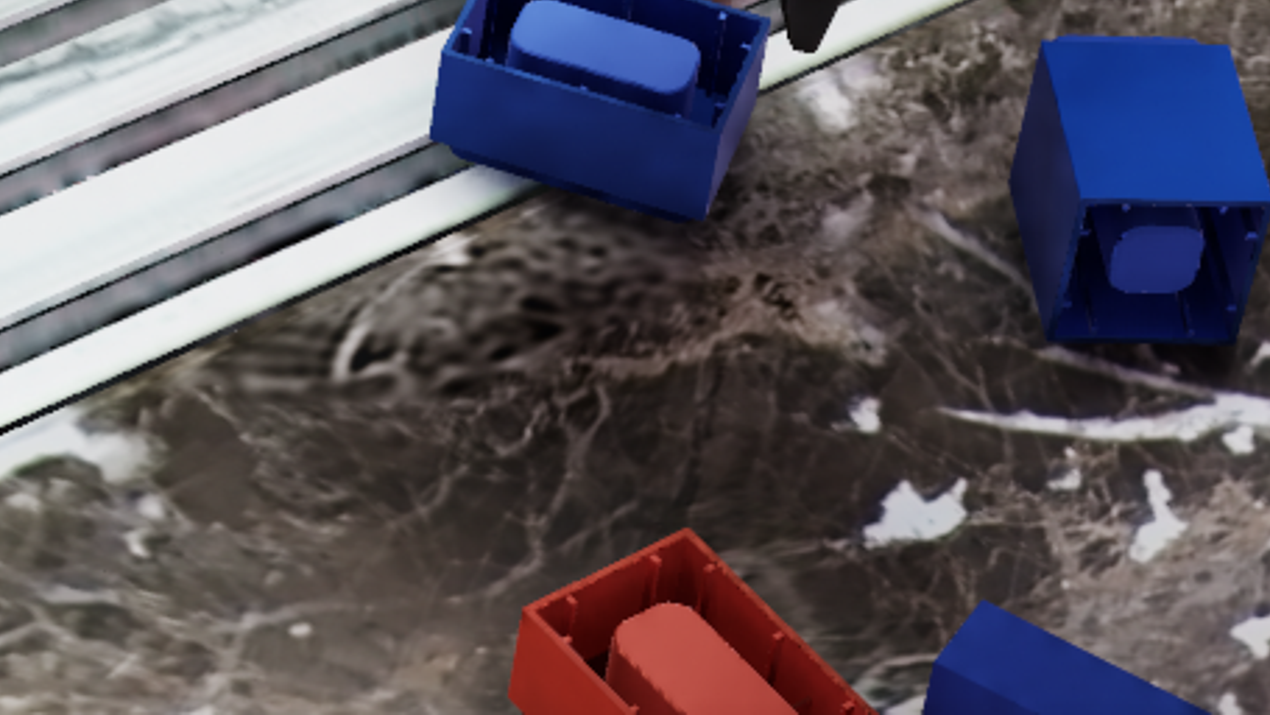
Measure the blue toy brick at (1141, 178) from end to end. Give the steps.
Physical size: about 5.0 cm
Edge pixels: (1139, 342), (1144, 36)
Apparent size = sqrt((1144 - 1139)^2 + (342 - 36)^2) = 306 px
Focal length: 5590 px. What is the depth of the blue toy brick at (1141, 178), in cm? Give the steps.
Depth = focal length * physical size / apparent size = 5590 * 5.0 / 306 = 91.3 cm
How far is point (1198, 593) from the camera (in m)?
0.867
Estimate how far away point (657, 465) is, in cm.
87.5
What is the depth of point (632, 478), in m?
0.872
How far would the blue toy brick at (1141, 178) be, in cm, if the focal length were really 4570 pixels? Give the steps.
Depth = focal length * physical size / apparent size = 4570 * 5.0 / 306 = 74.7 cm
